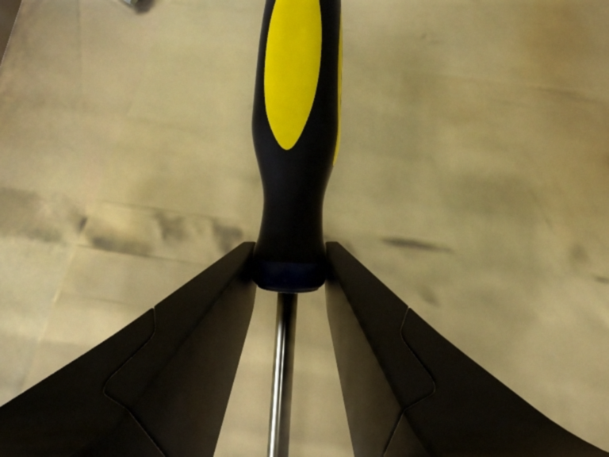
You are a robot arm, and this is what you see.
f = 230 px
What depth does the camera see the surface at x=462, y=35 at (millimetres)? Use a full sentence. Looking through the camera, the surface at x=462, y=35 is about 126 millimetres away.
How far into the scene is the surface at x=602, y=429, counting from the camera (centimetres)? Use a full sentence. Along the camera's viewing axis, the surface at x=602, y=429 is 10.2 centimetres out.
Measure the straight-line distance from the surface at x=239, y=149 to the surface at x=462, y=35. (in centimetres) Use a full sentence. The Euclidean distance from the surface at x=239, y=149 to the surface at x=462, y=35 measures 13.5 centimetres.
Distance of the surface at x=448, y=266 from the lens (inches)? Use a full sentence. Relative to the camera, the surface at x=448, y=266 sits at a depth of 4.4 inches.
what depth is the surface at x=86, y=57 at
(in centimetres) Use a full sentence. Seen from the camera, the surface at x=86, y=57 lies at a depth of 12.8 centimetres.
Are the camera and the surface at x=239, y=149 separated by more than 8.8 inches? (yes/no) no
